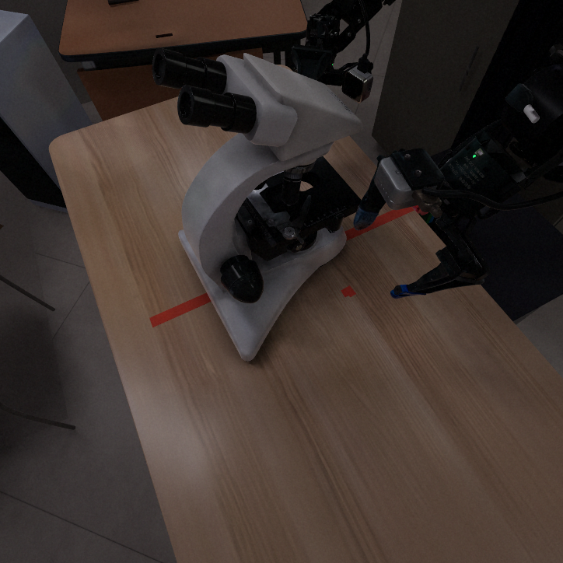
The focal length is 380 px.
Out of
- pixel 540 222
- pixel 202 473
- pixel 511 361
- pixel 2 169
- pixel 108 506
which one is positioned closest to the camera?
pixel 202 473

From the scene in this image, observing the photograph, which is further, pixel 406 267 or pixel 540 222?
pixel 540 222

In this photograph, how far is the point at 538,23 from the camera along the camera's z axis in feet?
1.533

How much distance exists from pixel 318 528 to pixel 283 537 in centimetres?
4.6

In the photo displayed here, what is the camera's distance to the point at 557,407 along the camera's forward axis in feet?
1.828

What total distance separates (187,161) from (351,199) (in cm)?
44.7

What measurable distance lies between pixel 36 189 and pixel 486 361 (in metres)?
1.739

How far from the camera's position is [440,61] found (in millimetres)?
1310

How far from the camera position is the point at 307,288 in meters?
0.660

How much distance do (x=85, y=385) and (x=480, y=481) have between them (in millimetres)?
1269

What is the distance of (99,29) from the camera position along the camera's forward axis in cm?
105.6

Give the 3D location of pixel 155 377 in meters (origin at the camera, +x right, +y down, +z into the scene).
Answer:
(-0.195, 0.149, 0.589)

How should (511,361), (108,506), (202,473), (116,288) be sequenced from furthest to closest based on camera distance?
1. (108,506)
2. (116,288)
3. (511,361)
4. (202,473)

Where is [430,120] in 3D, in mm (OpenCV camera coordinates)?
(562, -607, 1461)

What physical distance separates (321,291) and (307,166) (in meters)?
0.257

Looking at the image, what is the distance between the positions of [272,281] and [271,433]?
0.227 meters

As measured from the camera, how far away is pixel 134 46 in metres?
1.019

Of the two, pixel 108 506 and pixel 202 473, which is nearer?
pixel 202 473

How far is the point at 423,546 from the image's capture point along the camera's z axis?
478 millimetres

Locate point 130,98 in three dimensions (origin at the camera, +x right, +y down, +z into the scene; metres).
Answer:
(-0.454, -0.550, 1.148)

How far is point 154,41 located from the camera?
1.025 m

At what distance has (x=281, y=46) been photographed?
1048 millimetres

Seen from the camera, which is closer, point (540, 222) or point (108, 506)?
point (540, 222)
